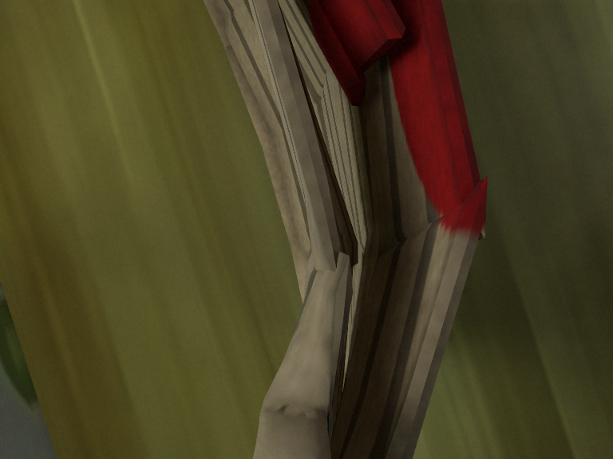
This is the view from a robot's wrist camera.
camera-nearest of pixel 232,225 and pixel 322,441: Pixel 322,441
pixel 61,198/pixel 605,144 farther from lens: Pixel 61,198
depth at pixel 167,160: 47.9 cm
camera-to-pixel 298,295 distance: 45.2 cm
distance between pixel 526,13 and pixel 61,198: 34.7 cm
